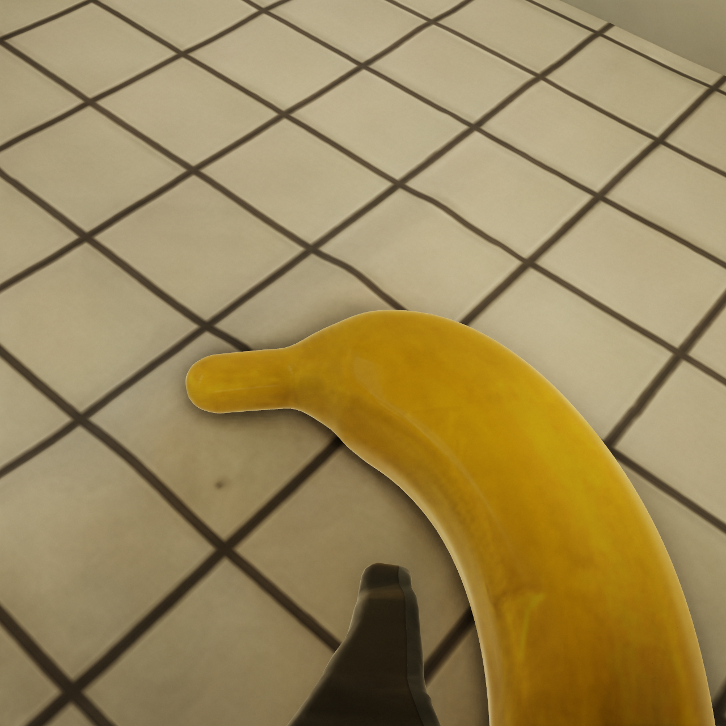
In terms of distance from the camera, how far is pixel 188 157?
256 mm

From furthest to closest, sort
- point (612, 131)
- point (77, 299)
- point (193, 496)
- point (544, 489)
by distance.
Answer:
point (612, 131), point (77, 299), point (193, 496), point (544, 489)

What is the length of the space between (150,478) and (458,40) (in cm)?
20.2

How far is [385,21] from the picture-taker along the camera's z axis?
310mm

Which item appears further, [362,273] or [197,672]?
[362,273]

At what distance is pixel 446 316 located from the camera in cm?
22.4

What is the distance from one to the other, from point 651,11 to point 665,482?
0.638 feet

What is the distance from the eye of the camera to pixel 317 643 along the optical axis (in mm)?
168

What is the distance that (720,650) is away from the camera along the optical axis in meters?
0.173

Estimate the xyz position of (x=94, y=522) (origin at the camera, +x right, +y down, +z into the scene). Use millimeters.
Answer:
(-57, 34, 178)

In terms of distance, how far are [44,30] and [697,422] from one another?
0.247 m

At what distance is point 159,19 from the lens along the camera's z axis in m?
0.301

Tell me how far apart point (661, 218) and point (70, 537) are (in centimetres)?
18.7

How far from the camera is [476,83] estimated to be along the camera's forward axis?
29.0 cm

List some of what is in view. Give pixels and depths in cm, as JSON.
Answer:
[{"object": "yellow banana", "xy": [632, 649], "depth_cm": 13.1}]

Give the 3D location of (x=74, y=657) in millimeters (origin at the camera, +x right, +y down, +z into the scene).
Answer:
(-56, 57, 163)

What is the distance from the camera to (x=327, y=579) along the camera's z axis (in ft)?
0.579

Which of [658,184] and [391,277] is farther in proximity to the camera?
[658,184]
